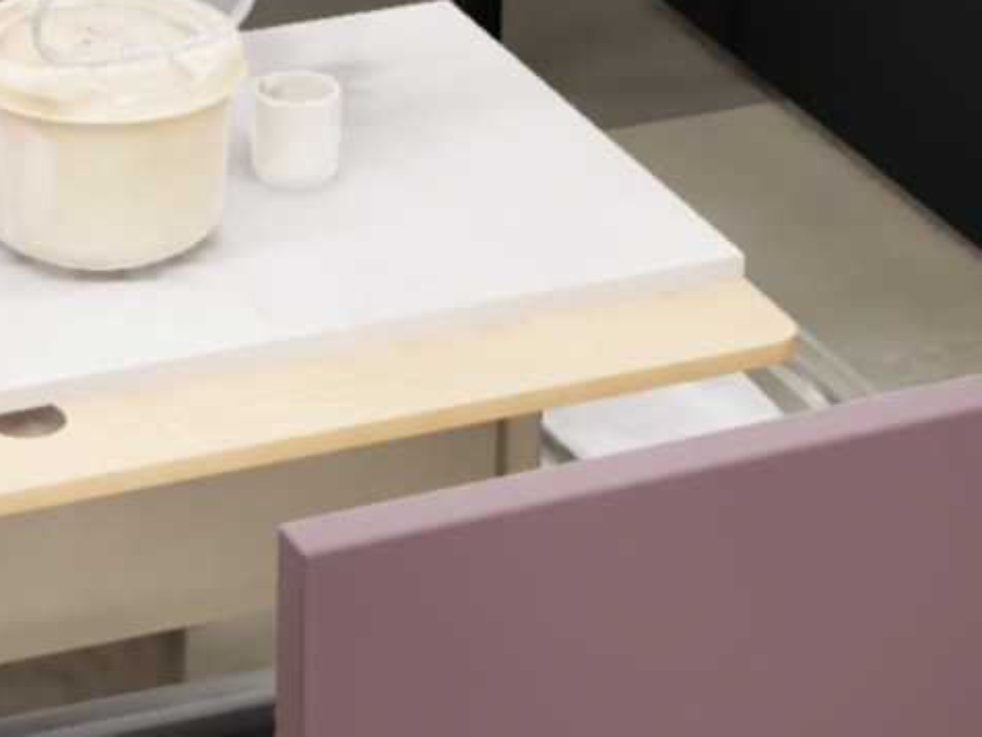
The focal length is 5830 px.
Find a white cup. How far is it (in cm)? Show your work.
Position in the image: (304, 135)
Endpoints: (296, 70), (296, 187)
Span in pixels = 187 − 70 = 117 px
Real span ≈ 9.0 cm
Distance from the camera = focal length × real span ÷ span in pixels = 5830 × 9.0 ÷ 117 = 448.5 cm
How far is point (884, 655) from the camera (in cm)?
261.5
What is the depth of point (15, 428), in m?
3.90
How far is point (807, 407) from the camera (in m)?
5.40
